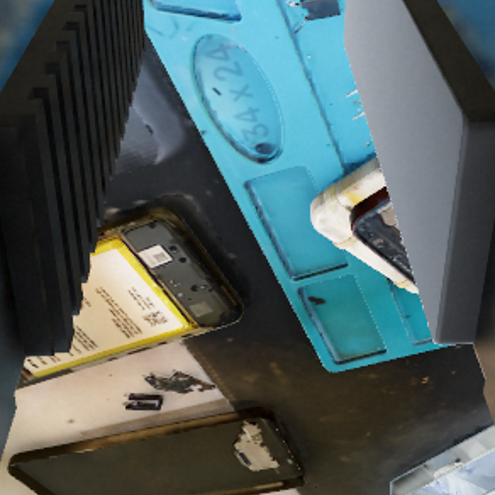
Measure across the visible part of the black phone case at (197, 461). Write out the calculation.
Physical size ≈ 14.4 cm
Edges: (37, 493), (291, 444)
Apparent size = √((291 − 37)² + (493 − 444)²) = 259 px
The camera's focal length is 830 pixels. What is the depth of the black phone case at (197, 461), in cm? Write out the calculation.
Distance from the camera = focal length × physical size / apparent size = 830 × 14.4 / 259 = 46.1 cm
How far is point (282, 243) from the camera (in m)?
0.34
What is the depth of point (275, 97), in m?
0.28
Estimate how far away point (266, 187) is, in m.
0.32
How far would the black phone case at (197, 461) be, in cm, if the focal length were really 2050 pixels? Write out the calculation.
Distance from the camera = focal length × physical size / apparent size = 2050 × 14.4 / 259 = 114.0 cm
